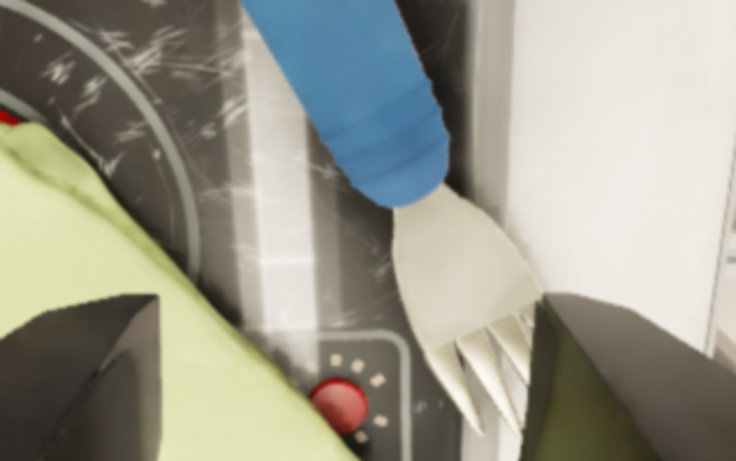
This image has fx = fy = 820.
Q: Given the surface at 508,258 and the surface at 565,399, return the one closer to the camera. Reply in plain English.
A: That's the surface at 565,399.
Q: Given the surface at 491,450 and the surface at 140,75, return the one closer to the camera. Reply in plain English.
A: That's the surface at 140,75.
Q: Given the surface at 406,121 and the surface at 549,283, return the one closer to the camera. Reply in plain English.
A: That's the surface at 406,121.
Q: what depth is the surface at 403,167 at
Reply in plain English.
A: The camera is 13.4 centimeters from the surface at 403,167.
Q: What distance is there between the surface at 403,167 and the surface at 491,450? Reply in plain English.
A: I get 6.8 centimeters.
